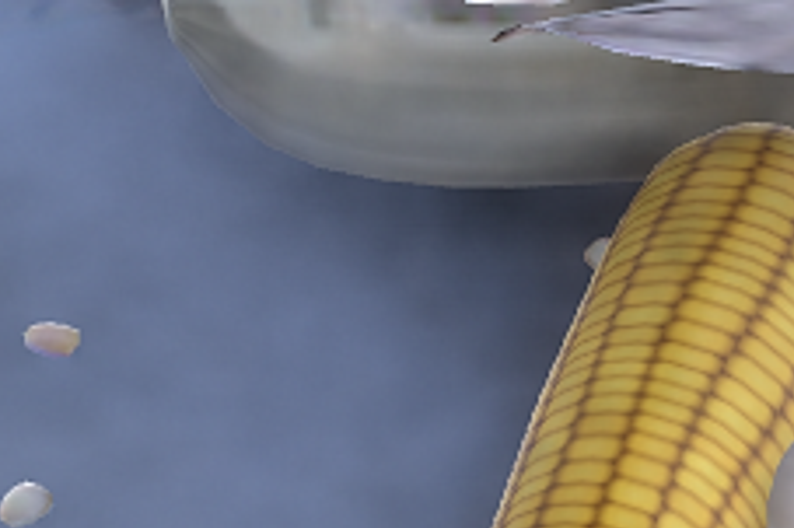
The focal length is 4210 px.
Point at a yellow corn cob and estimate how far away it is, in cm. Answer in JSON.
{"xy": [704, 277], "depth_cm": 68.2}
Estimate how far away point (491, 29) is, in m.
0.723
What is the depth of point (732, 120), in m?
0.749
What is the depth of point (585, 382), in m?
0.669
